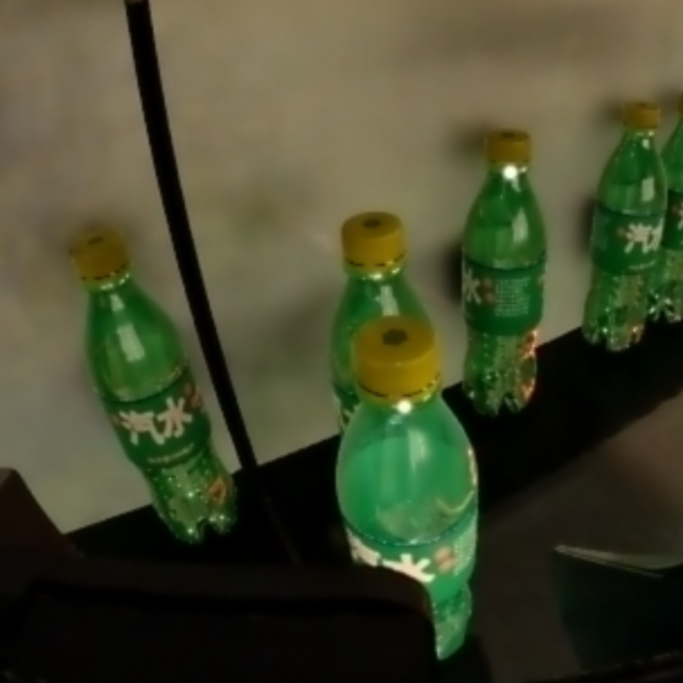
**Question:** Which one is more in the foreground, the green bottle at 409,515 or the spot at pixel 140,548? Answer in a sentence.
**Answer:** The green bottle at 409,515 is nearer the lens.

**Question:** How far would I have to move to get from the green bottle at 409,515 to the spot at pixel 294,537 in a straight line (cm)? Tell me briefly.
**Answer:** Close to 21.3 centimetres.

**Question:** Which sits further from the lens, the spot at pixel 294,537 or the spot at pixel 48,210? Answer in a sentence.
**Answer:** I think the spot at pixel 294,537.

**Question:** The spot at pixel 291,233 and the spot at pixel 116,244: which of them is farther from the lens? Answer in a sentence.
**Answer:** The spot at pixel 291,233 lies farther out.

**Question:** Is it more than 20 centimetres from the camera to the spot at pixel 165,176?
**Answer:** Yes

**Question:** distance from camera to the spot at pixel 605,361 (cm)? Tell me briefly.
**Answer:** About 52.0 centimetres.

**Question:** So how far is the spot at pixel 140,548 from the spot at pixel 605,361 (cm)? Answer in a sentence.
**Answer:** My estimate is 42.4 centimetres.

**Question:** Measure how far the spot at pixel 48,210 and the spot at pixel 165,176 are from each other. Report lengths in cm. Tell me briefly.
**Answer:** Approximately 7.1 centimetres.

